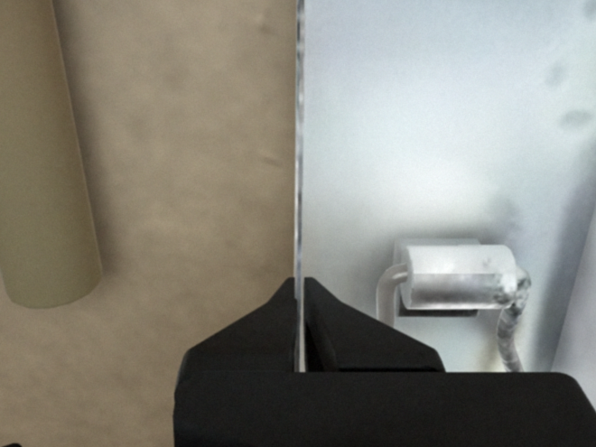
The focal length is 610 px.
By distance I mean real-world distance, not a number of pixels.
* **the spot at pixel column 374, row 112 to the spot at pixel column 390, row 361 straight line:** 10 centimetres
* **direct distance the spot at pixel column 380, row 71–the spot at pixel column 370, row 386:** 10 centimetres
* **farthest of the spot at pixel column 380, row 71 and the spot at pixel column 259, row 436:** the spot at pixel column 380, row 71
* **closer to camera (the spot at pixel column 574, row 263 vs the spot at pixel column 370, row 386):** the spot at pixel column 370, row 386
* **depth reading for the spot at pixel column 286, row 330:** 12 centimetres
